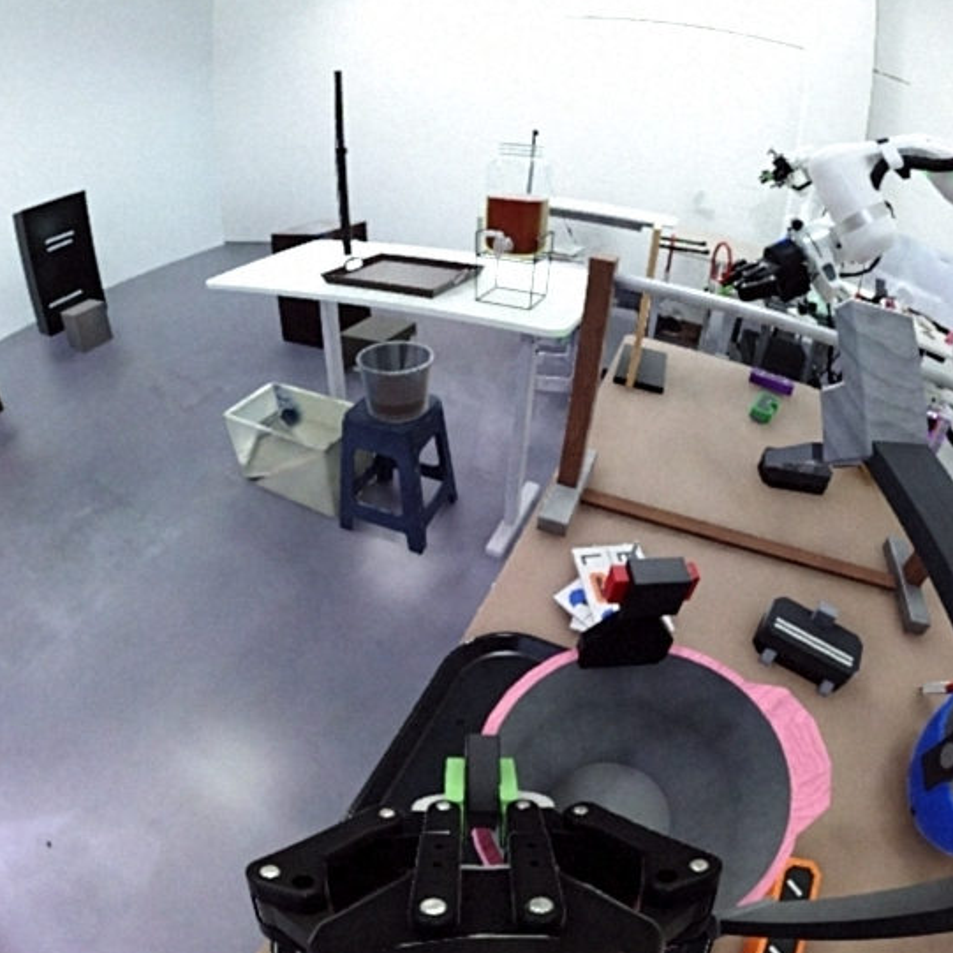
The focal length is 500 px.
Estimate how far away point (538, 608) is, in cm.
44.4
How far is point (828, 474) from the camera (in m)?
0.573
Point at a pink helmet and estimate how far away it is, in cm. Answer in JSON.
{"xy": [744, 791], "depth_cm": 19.2}
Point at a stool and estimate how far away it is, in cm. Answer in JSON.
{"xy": [400, 437], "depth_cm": 146.1}
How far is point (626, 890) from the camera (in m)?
0.105
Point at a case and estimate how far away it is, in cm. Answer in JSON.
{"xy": [812, 647], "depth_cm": 35.6}
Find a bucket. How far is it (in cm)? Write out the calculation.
Pixel: (402, 400)
Endpoints: (362, 382), (429, 382)
Size in the image = 429 − 362 = 67 px
Actual size ≈ 19.7 cm
Distance from the camera = focal length × actual size / size in the image = 500 × 19.7 / 67 = 147.0 cm
